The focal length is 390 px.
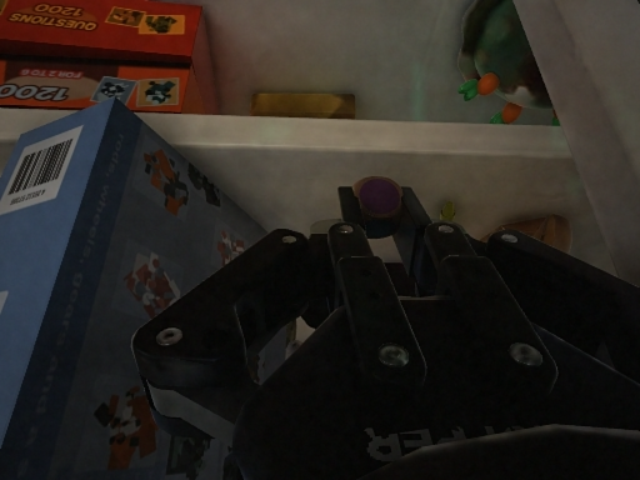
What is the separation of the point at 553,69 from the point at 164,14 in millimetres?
373

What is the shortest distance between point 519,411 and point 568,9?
0.212 m

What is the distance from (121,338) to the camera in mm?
136

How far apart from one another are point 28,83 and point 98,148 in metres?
0.307

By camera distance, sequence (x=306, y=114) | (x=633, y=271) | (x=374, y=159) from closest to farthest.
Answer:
1. (x=633, y=271)
2. (x=374, y=159)
3. (x=306, y=114)

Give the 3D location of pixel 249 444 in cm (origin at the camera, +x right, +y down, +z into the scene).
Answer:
(-1.2, 3.4, 6.6)

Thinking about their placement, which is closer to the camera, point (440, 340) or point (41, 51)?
point (440, 340)

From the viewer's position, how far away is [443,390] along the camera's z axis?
74mm

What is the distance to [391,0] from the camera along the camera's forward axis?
1.342ft

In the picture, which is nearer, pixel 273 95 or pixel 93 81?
pixel 93 81

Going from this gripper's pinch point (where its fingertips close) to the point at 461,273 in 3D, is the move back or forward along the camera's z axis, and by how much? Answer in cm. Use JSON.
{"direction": "back", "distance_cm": 7.2}

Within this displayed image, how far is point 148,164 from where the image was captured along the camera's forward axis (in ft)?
0.537

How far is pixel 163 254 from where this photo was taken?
0.162 m

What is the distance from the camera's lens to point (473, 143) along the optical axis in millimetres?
188

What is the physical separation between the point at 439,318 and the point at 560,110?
160 millimetres

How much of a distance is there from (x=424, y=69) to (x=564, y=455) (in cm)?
51.6

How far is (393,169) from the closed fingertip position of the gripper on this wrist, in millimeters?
37

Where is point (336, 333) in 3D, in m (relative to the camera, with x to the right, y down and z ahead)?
(0.004, 0.021, 0.087)

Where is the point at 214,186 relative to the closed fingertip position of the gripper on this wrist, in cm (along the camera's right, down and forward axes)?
(-7.9, -1.4, 3.7)

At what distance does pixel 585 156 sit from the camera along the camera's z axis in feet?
0.577

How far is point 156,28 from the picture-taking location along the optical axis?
0.390 m

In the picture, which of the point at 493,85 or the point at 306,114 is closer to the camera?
the point at 493,85

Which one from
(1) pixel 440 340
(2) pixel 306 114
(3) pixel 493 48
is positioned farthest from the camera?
(2) pixel 306 114

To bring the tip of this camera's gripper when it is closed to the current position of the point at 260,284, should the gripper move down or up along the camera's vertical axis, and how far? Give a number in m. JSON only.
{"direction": "down", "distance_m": 0.026}

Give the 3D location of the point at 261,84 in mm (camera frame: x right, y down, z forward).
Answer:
(-75, -202, 505)

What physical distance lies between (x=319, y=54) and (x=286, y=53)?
0.039 metres

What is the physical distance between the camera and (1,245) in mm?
139
